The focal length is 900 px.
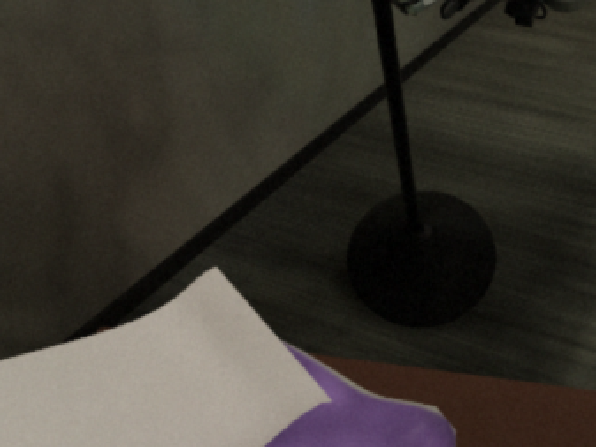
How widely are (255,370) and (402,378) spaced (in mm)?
163

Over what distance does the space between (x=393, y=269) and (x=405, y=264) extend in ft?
0.095

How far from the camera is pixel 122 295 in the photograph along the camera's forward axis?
5.337 feet

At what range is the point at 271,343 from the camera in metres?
0.232

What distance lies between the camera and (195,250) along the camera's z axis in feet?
6.036

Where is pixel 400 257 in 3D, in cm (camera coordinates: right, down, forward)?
(17.8, 6.1, 163.5)

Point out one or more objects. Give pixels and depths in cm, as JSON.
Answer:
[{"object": "black clothes rack", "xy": [432, 258], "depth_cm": 162.5}]

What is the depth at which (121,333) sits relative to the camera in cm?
19.3

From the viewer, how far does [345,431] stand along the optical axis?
22.0cm

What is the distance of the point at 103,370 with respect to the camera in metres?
0.189

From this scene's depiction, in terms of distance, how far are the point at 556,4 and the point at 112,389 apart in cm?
100.6

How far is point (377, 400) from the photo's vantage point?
0.778 ft

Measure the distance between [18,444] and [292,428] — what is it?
7.0 centimetres

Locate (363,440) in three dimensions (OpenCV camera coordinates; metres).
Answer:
(0.015, 0.052, 0.219)

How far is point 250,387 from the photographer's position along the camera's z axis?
0.712 ft
